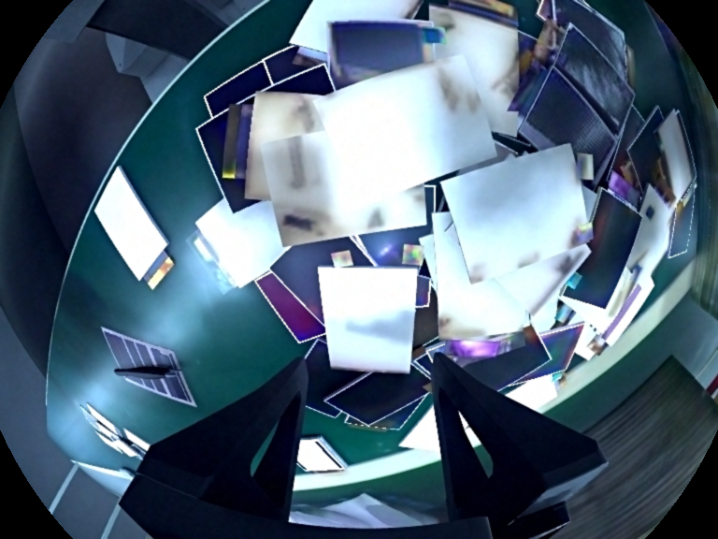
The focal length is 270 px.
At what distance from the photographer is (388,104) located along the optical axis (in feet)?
0.28

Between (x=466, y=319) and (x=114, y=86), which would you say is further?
(x=114, y=86)

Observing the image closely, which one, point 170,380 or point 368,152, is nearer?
point 368,152

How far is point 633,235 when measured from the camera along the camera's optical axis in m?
0.10

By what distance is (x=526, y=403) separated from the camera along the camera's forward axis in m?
0.17

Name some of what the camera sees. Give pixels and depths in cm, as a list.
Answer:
- white panel (363, 303): 12.6 cm
- display panel (658, 218): 9.5 cm

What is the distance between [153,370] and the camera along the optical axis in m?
0.17

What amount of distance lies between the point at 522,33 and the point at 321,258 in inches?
6.09

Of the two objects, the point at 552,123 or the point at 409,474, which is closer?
the point at 552,123

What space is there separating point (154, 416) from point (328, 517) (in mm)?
259

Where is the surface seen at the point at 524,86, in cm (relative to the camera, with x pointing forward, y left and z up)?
(8.9, -7.7, 8.5)

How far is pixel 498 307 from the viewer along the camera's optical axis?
116 millimetres

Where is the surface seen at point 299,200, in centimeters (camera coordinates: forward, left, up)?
(10.1, 2.3, 2.7)

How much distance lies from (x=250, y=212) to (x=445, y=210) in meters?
0.09

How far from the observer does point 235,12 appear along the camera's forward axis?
41.1 cm

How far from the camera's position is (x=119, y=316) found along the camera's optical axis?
0.521 feet

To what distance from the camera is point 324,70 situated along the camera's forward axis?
0.08m

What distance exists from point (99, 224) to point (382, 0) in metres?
0.22
